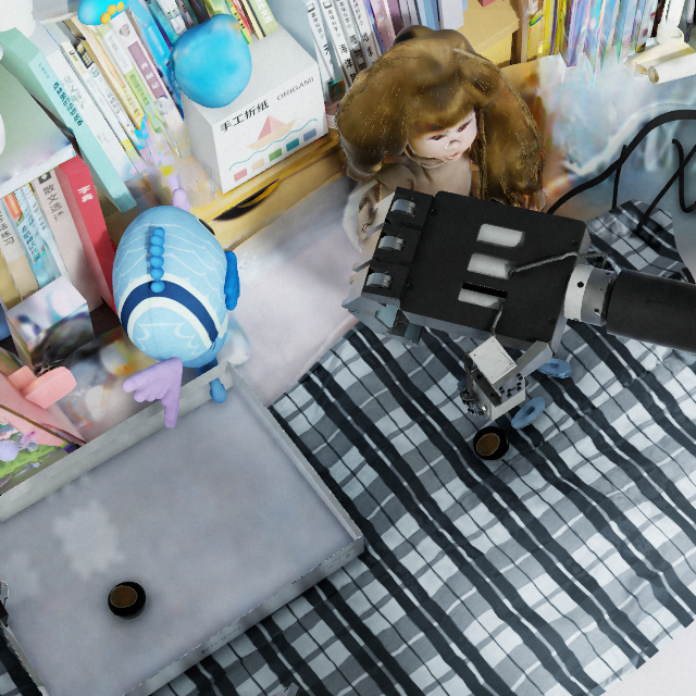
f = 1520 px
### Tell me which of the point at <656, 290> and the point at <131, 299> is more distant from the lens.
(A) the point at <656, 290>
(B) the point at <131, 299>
B

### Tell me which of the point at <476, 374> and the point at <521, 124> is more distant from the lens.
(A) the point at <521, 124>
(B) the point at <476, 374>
A

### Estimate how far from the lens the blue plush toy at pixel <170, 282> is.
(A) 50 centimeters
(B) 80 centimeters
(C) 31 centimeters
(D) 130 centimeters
D

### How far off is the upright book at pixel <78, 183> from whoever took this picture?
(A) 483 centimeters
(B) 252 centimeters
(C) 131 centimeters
C

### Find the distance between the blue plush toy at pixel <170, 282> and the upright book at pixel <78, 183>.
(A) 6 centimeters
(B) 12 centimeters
B

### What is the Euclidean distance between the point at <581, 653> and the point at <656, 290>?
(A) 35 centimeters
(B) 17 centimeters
A

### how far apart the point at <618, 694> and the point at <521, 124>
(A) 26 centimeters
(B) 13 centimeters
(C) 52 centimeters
C

